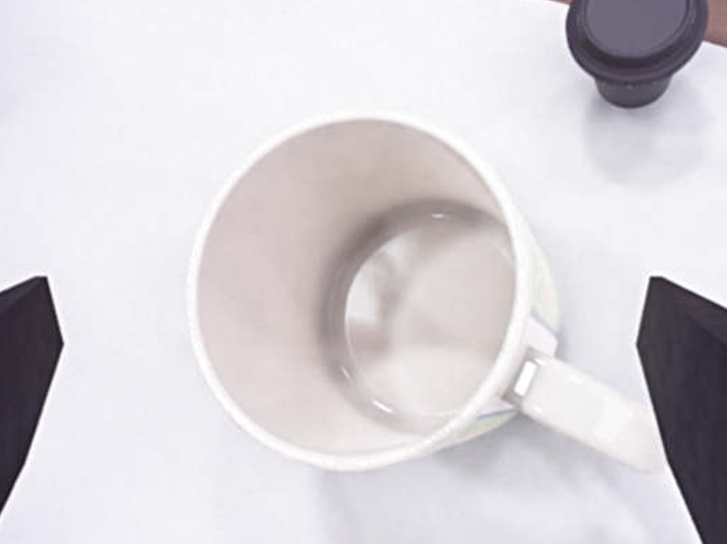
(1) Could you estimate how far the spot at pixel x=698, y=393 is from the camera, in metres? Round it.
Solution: 0.08 m.
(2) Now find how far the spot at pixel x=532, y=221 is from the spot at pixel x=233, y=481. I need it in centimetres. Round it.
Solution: 13 cm.
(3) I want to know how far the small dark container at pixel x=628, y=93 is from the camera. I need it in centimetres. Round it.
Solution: 22 cm.
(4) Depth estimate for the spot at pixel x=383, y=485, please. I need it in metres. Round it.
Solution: 0.24 m.
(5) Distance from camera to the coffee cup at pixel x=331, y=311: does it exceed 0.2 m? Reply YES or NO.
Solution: YES.
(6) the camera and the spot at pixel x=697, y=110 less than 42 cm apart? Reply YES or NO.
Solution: YES.
